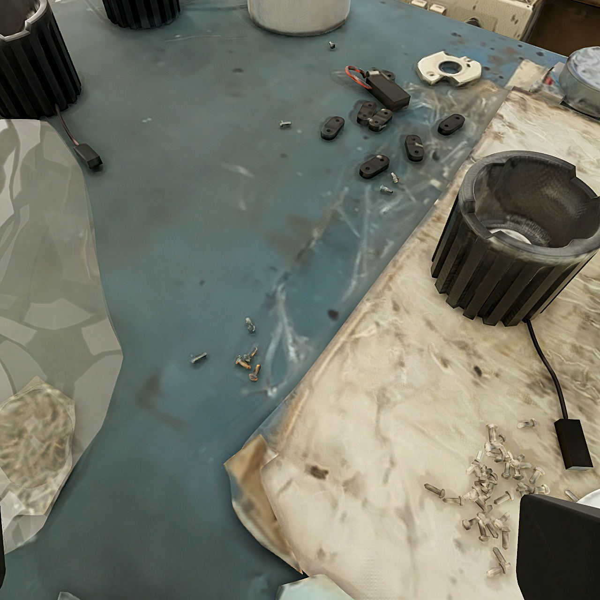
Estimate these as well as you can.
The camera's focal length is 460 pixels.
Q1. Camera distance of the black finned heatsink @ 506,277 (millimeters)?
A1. Close to 193 mm.

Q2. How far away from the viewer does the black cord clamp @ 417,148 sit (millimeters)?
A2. Around 287 mm.

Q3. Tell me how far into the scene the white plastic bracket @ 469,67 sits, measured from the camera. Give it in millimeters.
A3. Somewhere near 337 mm.

